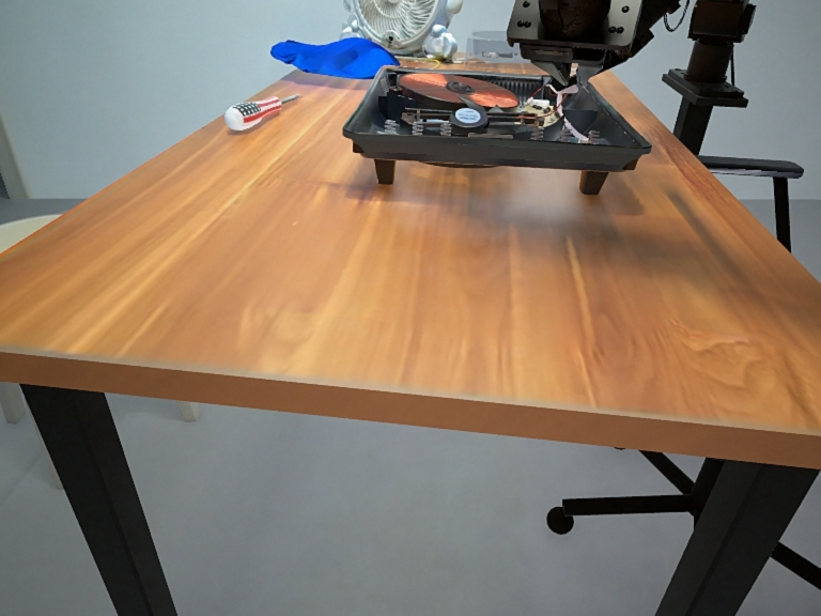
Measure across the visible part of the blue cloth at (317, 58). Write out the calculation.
Real size ~ 20.3 cm
Endpoints: (275, 58), (396, 58)
Size in the image = 396 - 275 = 121 px
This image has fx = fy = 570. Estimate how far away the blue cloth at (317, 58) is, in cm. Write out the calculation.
Distance = focal length * real size / size in the image = 570 * 20.3 / 121 = 95.6 cm
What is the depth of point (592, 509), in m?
1.03
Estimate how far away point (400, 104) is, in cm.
64.8
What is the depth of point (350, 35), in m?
1.20
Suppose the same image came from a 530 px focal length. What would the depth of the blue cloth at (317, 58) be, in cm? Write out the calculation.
Distance = focal length * real size / size in the image = 530 * 20.3 / 121 = 88.9 cm
